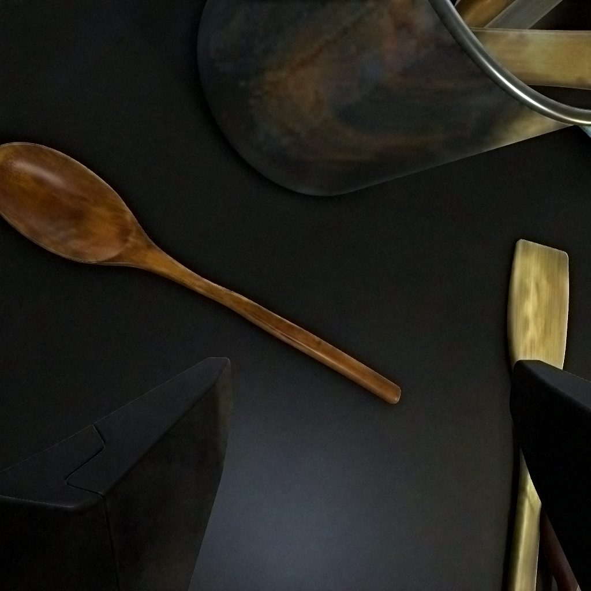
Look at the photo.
The picture puts the light wooden spatula at (535, 303) at a depth of 383 millimeters.
Between point (184, 462) and point (154, 199), the one lying at greater depth is point (154, 199).
The range from the camera to the small brown wooden spoon at (40, 205) is 242 millimeters.
Point (21, 138) is at a depth of 247 millimeters.
